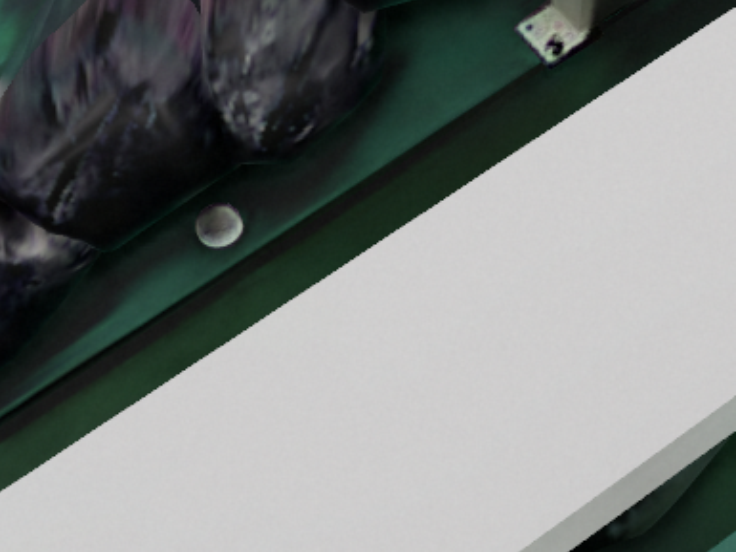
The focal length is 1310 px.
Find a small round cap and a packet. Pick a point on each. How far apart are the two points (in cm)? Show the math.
Small round cap: at (216, 220), depth ≈ 92.5 cm
Packet: at (108, 151), depth ≈ 85.6 cm
Difference in the image plane ≈ 8.7 cm
Depth difference = 92.5 − 85.6 = 6.9 cm
Distance = √(difference in the image plane² + depth difference²) = √(8.7² + 6.9²) = 11.1 cm
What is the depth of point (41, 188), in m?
0.851
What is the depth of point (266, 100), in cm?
89.2
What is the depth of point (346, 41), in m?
0.918
